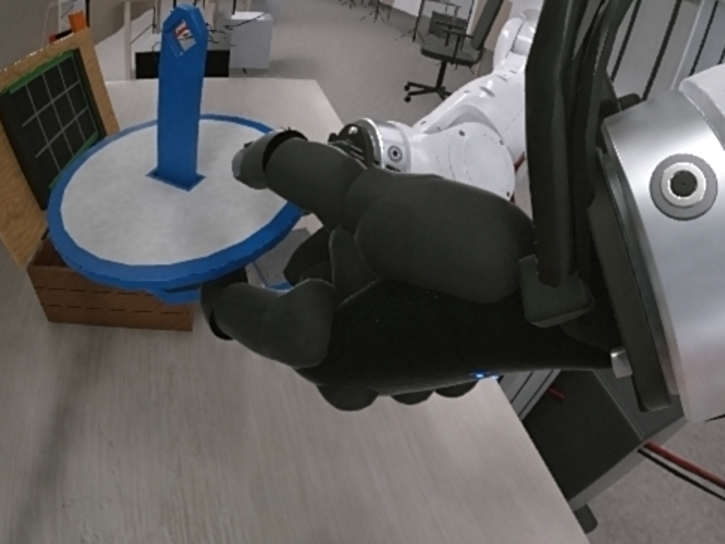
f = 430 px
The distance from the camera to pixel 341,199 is 0.128 m.
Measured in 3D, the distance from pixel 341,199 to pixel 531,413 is 0.647 m.
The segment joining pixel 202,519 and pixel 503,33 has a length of 0.622 m.
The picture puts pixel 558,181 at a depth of 0.076 m.
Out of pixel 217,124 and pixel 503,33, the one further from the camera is pixel 503,33.
